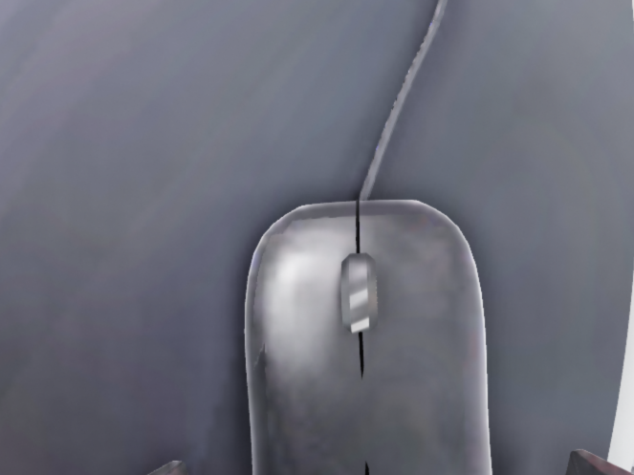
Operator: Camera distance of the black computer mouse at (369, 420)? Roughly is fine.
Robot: 0.09 m
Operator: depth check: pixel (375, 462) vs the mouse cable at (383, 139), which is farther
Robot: the mouse cable at (383, 139)
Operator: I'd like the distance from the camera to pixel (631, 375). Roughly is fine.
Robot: 0.12 m
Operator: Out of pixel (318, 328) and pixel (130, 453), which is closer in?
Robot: pixel (318, 328)
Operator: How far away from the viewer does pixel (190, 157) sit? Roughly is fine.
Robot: 0.14 m
